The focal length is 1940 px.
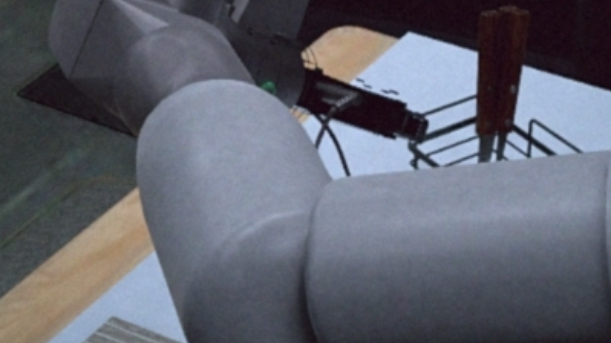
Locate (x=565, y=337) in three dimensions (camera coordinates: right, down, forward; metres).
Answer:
(0.101, 0.064, 0.750)

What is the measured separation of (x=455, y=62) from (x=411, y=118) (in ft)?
1.662

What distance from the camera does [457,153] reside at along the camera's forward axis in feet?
5.456

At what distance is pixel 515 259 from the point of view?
74.5 cm

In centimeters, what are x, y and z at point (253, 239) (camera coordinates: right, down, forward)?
(-2.1, 2.7, 78.4)

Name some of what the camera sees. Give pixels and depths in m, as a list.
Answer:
- wooden handled utensil (509, 103): 1.452 m

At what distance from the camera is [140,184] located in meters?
0.912

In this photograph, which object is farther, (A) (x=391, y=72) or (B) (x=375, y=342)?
(A) (x=391, y=72)

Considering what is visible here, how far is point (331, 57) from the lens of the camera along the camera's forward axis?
1.839m

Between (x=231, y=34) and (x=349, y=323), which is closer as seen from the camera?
(x=349, y=323)

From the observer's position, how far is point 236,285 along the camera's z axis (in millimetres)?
783

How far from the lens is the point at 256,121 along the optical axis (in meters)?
0.872

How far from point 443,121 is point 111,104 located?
705 millimetres

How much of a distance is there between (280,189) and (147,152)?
113 millimetres

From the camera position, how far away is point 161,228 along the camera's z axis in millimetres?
852

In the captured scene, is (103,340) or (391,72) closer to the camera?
(103,340)

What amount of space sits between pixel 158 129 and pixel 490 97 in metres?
0.586

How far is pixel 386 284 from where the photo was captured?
76.5 centimetres
